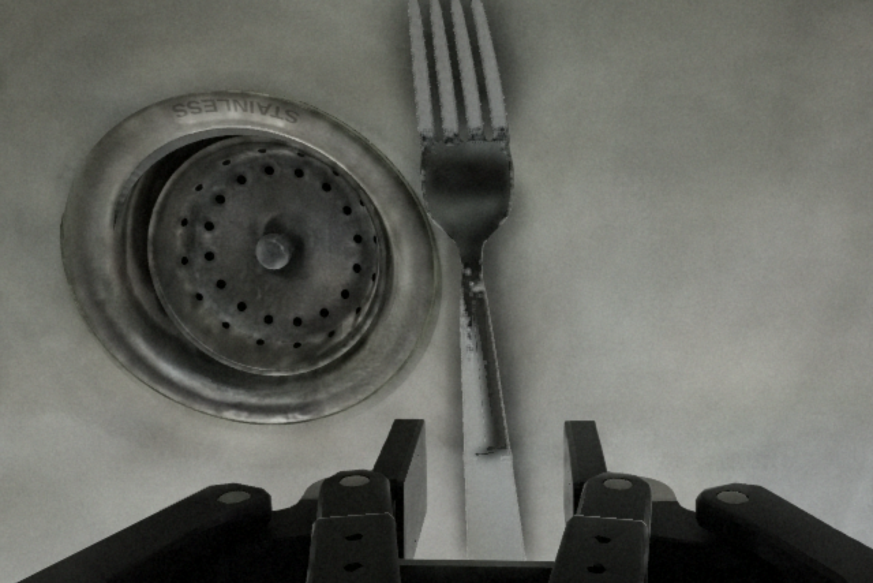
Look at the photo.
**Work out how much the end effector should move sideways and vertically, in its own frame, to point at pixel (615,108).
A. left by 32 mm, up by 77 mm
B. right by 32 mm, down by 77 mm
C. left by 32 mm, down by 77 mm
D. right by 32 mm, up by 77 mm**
D

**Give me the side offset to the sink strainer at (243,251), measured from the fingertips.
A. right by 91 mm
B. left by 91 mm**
B

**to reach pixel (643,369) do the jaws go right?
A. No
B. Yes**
B

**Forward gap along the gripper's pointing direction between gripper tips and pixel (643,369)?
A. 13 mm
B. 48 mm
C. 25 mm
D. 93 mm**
D

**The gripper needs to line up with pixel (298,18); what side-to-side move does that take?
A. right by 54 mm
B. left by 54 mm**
B

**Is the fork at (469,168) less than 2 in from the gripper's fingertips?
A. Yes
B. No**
B

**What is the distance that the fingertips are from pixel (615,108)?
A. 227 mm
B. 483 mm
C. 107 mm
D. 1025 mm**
C

